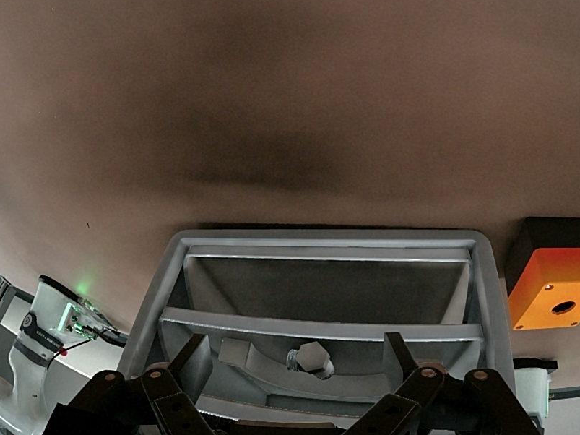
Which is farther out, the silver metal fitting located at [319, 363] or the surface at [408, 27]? the silver metal fitting located at [319, 363]
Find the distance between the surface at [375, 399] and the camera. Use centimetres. around 40.3 centimetres
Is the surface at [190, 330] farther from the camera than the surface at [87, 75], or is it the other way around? the surface at [190, 330]
